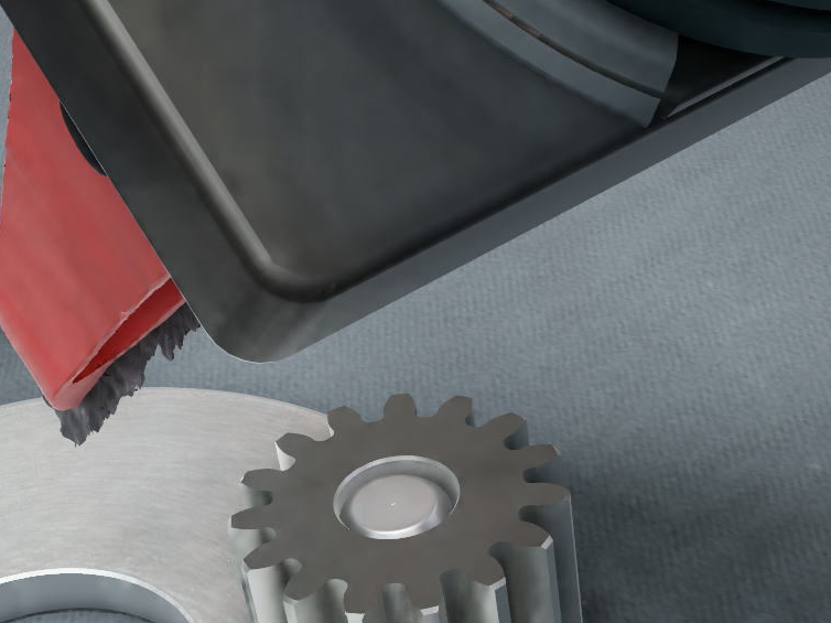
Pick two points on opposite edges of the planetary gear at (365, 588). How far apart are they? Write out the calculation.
Actual span ≈ 4.1 cm
Endpoints: (249, 616), (574, 540)
Span in the image = √((574 - 249)² + (616 - 540)²) = 334 px
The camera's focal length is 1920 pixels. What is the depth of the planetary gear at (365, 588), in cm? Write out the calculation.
Distance from the camera = focal length × actual span / span in the image = 1920 × 4.1 / 334 = 23.6 cm
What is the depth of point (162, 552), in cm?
27.7
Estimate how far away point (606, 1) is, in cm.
12.7
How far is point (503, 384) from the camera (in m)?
0.31
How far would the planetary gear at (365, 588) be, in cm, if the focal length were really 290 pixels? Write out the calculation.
Distance from the camera = focal length × actual span / span in the image = 290 × 4.1 / 334 = 3.6 cm
